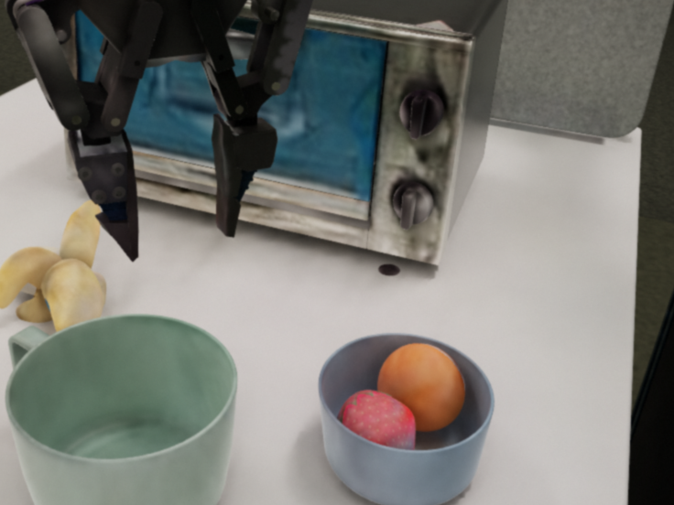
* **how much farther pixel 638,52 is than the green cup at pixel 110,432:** 43.2 centimeters
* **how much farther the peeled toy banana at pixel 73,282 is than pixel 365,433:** 12.1 centimeters
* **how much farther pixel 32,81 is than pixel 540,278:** 32.7 centimeters
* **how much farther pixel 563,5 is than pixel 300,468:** 44.3 centimeters
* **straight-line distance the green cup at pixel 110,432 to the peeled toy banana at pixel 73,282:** 13.3 centimeters
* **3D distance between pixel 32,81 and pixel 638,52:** 75.3 centimeters
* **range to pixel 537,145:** 99.8 centimeters
